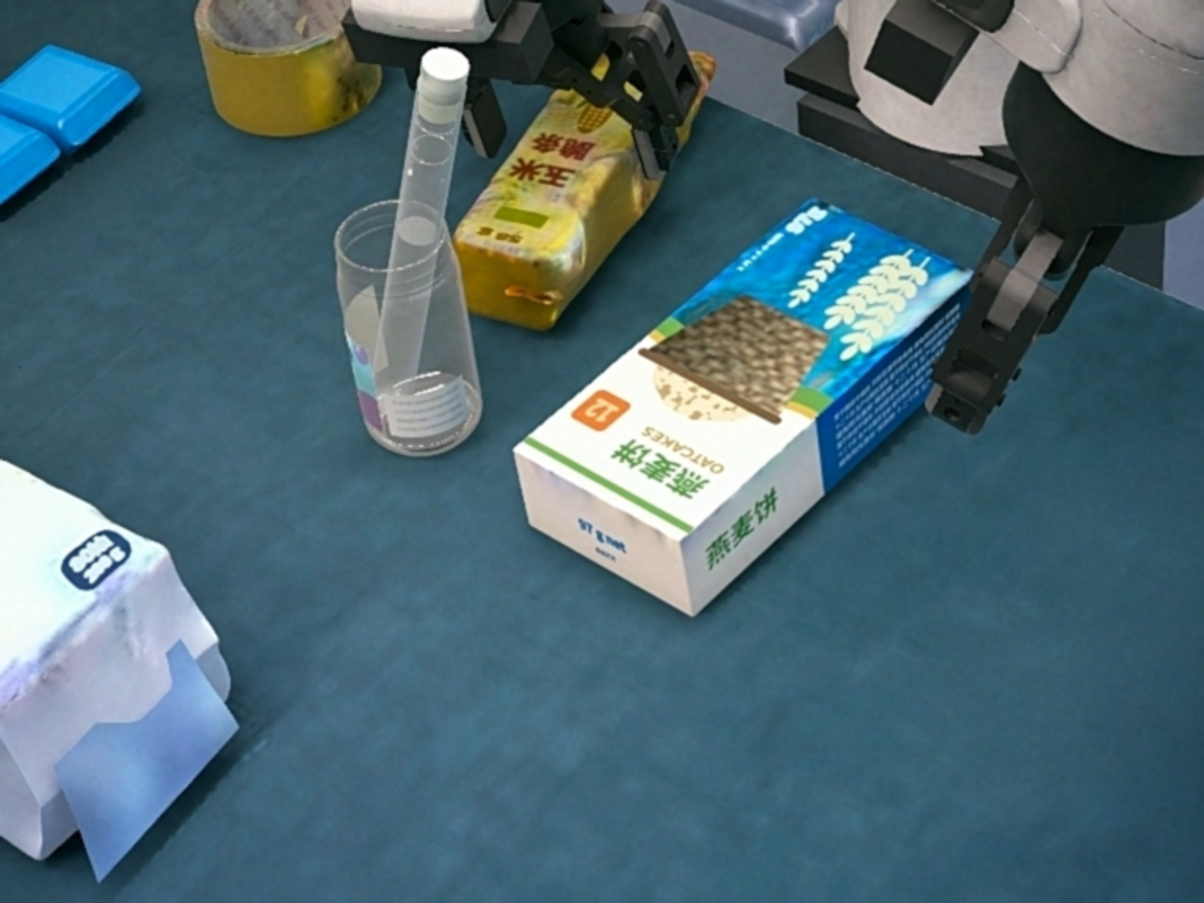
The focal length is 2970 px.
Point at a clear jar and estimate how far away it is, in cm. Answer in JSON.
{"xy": [403, 317], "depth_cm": 130.6}
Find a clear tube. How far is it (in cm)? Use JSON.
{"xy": [417, 198], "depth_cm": 127.4}
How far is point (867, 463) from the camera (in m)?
1.341
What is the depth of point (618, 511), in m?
1.266
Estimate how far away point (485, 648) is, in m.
1.280
